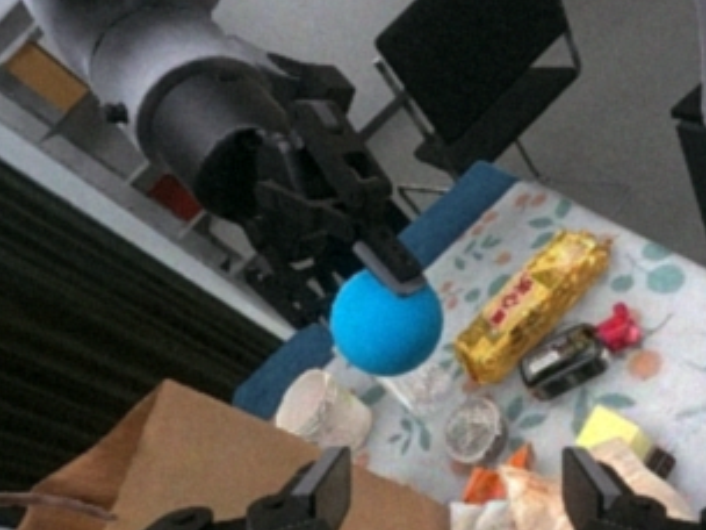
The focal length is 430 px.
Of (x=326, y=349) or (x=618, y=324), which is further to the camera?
(x=326, y=349)

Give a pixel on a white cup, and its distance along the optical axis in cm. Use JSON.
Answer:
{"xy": [314, 419], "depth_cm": 44.3}

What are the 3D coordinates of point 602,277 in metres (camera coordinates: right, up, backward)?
(0.257, -0.013, -0.378)

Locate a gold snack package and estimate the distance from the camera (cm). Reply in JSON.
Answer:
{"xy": [498, 335], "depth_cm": 37.9}

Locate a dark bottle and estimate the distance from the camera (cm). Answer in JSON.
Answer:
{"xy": [546, 382], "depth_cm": 32.4}

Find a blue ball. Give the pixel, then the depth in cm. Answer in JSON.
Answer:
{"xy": [377, 326], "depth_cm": 20.9}

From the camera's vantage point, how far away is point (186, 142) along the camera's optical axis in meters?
0.264

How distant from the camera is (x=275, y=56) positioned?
0.322 meters

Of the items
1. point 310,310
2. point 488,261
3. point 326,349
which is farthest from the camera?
point 326,349

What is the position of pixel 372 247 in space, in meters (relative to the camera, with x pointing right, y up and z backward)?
(0.017, 0.007, -0.220)

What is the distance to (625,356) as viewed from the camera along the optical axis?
1.021 ft

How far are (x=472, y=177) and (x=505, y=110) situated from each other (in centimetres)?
73.8

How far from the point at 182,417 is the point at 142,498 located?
0.133ft

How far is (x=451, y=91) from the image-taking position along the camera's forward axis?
42.22 inches

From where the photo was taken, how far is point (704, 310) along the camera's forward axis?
284 mm

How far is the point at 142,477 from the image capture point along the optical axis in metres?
0.195

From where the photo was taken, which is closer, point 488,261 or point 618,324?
point 618,324

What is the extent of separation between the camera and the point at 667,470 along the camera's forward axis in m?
0.231

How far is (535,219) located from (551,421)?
0.892 feet

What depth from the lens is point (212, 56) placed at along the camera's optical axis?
274mm

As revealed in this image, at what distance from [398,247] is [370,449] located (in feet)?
1.083
